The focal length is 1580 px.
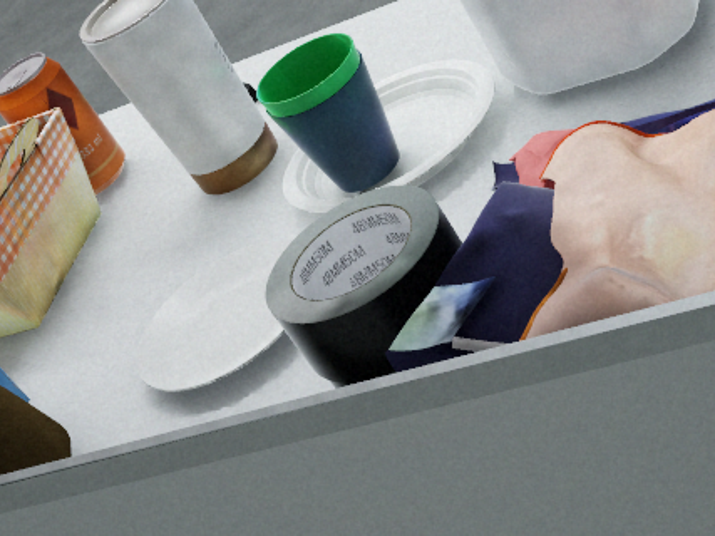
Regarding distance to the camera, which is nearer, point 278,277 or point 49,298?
point 278,277

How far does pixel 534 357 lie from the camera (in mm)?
723

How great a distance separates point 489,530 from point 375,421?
0.09 meters

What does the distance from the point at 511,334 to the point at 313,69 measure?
1.324 feet

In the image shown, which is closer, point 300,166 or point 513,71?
point 513,71

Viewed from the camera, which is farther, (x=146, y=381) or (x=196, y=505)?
(x=146, y=381)

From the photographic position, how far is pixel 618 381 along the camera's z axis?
69.7 cm

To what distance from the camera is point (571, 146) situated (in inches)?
34.45

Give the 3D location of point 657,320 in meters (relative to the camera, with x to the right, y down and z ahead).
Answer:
(0.132, 0.023, 0.698)

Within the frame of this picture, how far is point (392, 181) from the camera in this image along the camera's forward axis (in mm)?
1088

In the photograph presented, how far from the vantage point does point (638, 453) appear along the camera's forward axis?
724 mm

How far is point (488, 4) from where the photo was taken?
1061 mm

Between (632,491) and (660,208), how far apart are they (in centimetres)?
14.9

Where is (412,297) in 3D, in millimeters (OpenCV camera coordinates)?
(30, 16, 850)

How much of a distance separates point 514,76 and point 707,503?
17.58 inches

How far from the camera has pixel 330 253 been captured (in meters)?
0.93

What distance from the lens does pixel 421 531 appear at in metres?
0.79
